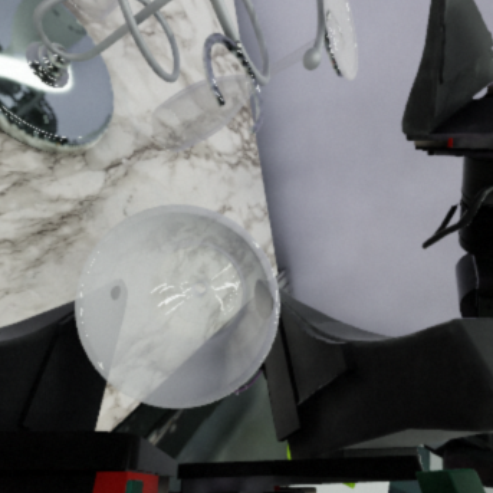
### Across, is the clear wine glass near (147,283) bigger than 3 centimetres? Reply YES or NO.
YES.

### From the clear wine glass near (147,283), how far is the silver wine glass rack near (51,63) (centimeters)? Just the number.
25.5

